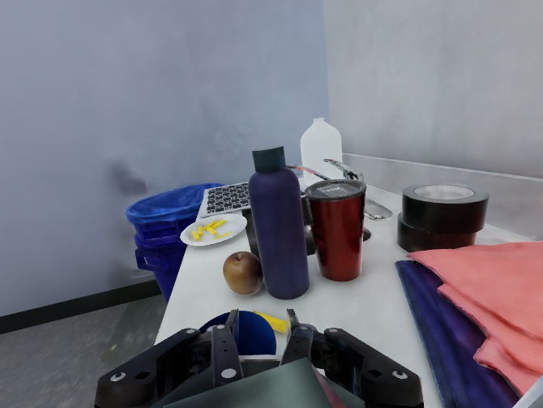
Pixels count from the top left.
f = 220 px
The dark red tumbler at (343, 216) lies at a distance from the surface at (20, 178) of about 195.7 cm.
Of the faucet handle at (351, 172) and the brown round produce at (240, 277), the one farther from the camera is the faucet handle.
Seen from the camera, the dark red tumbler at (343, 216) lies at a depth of 29.9 cm.
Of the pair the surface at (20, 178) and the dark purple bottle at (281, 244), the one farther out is the surface at (20, 178).
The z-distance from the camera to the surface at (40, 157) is 130.2 cm.
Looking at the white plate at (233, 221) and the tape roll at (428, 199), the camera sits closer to the tape roll.
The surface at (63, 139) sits 130.0 cm from the camera.
